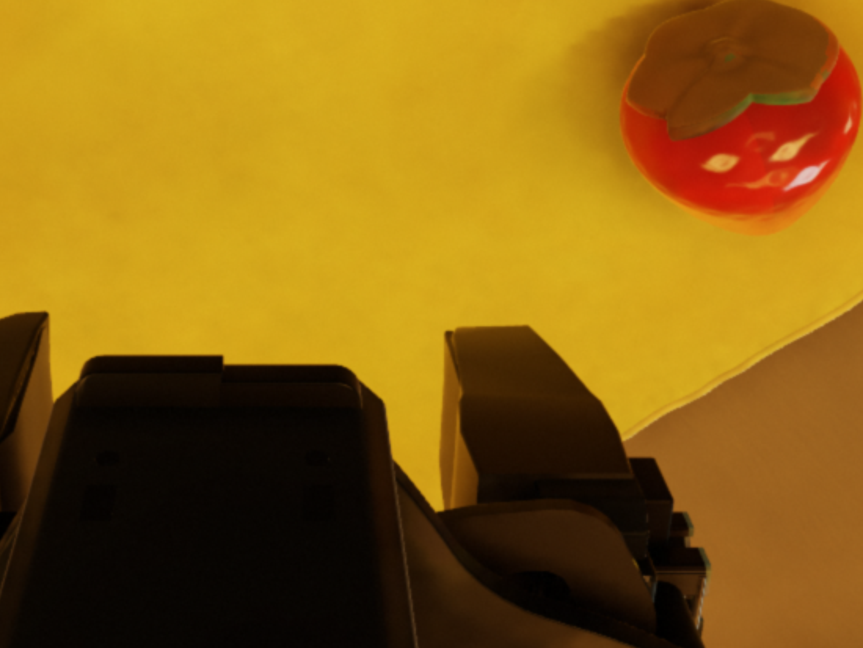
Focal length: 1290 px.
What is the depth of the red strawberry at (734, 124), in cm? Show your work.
True span ≈ 4.1 cm
Edge pixels: (690, 213), (793, 6)
Apparent span = √((793 - 690)² + (213 - 6)²) = 231 px
Depth = focal length × true span / apparent span = 1290 × 4.1 / 231 = 22.9 cm
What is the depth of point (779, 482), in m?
0.299
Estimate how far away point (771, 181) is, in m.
0.219
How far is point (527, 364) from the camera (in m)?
0.158
